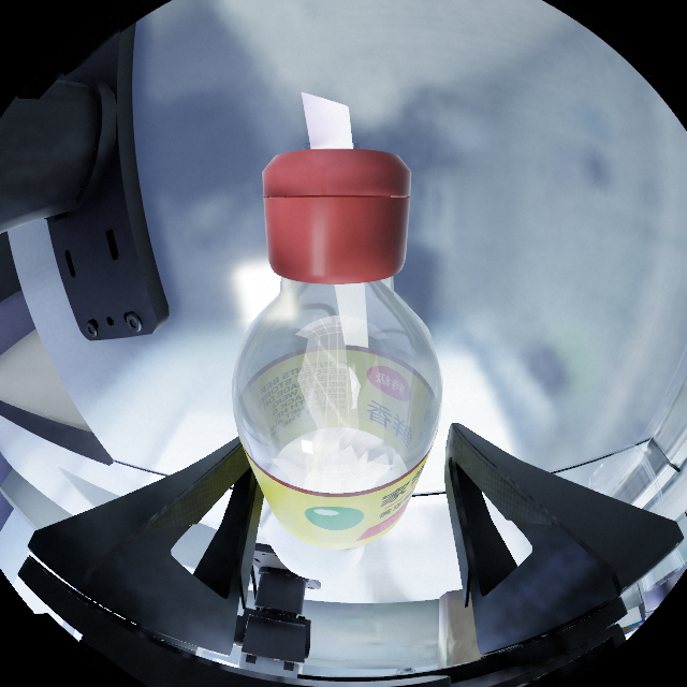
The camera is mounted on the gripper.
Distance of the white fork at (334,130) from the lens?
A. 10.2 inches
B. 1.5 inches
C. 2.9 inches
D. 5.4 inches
C

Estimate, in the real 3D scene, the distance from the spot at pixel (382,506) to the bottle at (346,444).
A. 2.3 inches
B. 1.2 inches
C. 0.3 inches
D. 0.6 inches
B

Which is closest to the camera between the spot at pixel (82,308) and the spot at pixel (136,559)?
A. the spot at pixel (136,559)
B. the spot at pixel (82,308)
A

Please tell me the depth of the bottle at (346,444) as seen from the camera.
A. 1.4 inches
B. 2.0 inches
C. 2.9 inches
B

